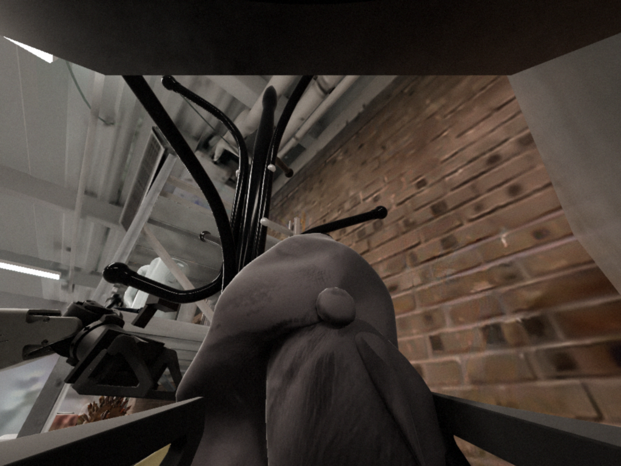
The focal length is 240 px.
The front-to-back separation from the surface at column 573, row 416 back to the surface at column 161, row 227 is 638 mm.
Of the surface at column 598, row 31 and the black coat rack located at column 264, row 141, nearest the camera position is the surface at column 598, row 31.
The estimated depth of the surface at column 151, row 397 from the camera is 330 mm.
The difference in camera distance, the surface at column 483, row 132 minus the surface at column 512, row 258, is 165 mm.
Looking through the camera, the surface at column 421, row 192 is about 790 mm away.
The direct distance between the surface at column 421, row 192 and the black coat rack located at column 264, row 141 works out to 598 mm.
